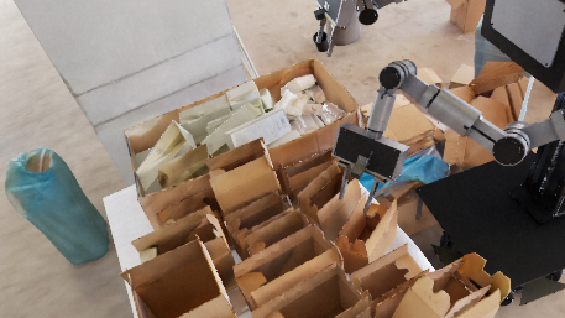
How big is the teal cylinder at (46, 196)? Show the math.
Physical size ~ 59.8 cm
Edges: (18, 154), (91, 261)
Size in the image = sqrt((91 - 18)**2 + (261 - 154)**2) = 130 px
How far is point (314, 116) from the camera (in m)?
1.60
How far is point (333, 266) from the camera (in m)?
1.04
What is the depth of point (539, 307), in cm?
174.1
